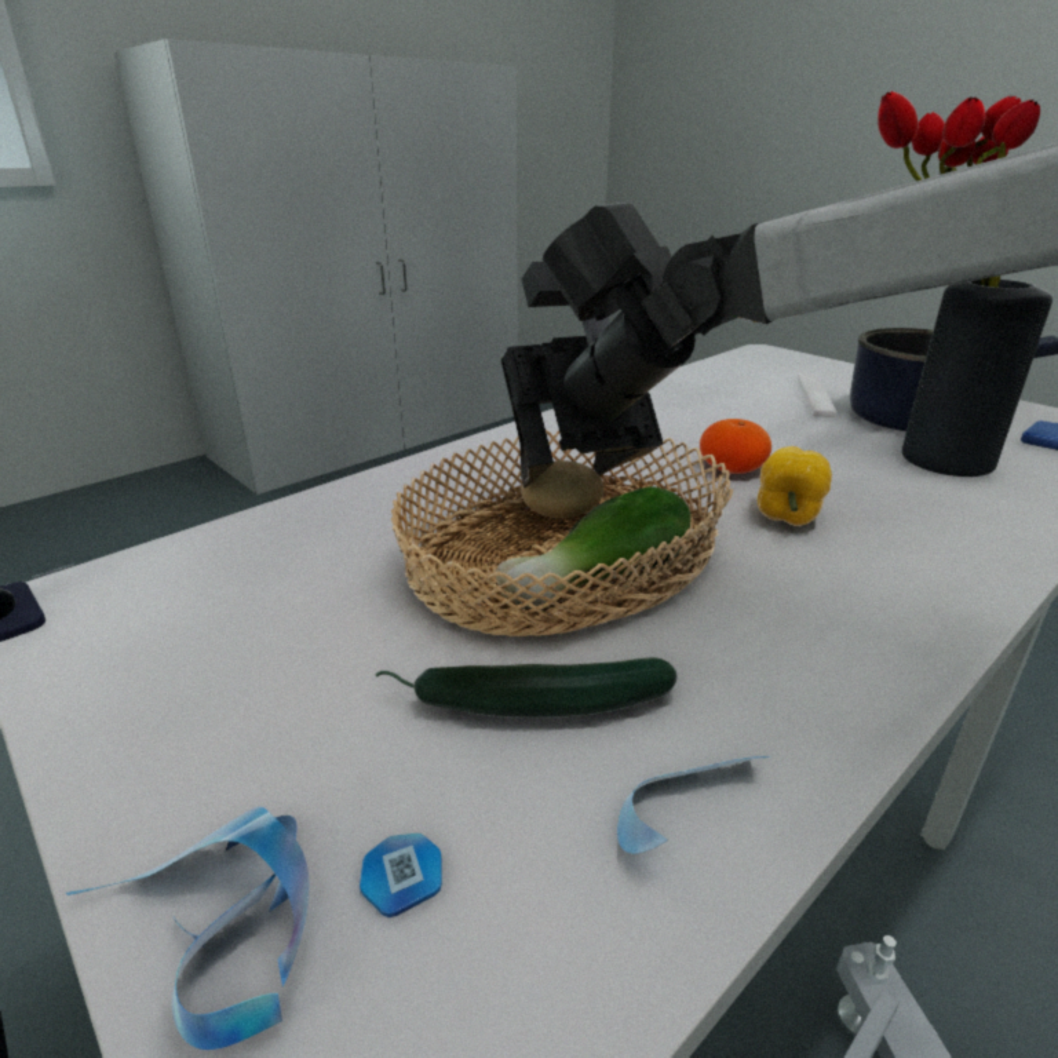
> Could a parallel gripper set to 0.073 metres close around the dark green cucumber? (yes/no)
Yes.
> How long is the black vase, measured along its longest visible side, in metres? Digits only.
0.208
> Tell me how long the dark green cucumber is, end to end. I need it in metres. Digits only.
0.163
